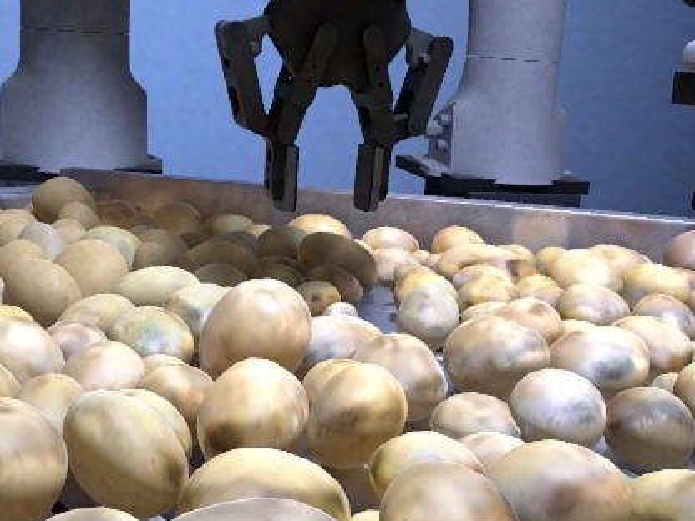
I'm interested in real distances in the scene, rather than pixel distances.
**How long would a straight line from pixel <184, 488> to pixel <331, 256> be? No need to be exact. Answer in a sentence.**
My estimate is 36 cm.

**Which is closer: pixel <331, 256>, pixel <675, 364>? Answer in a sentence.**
Pixel <675, 364> is closer.

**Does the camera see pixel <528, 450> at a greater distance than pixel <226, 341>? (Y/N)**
N

